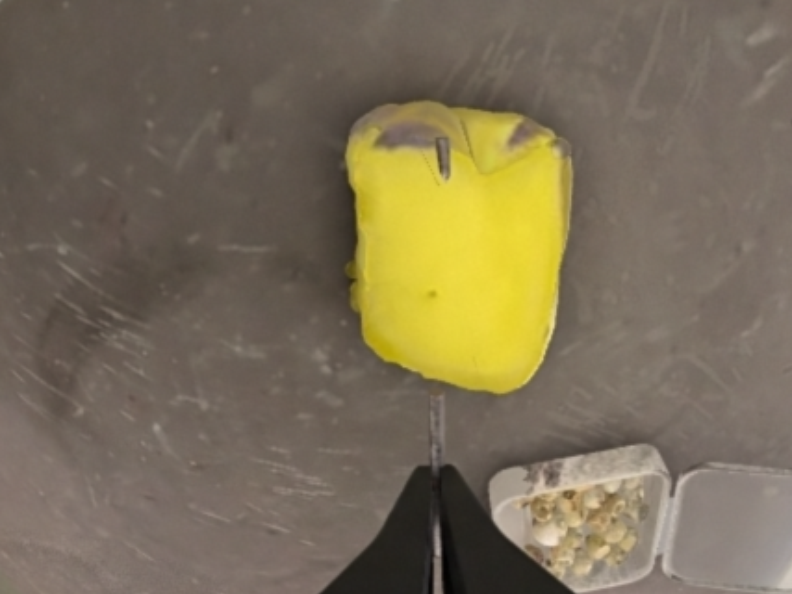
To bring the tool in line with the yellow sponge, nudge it right.
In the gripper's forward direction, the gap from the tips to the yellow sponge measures 2.6 cm.
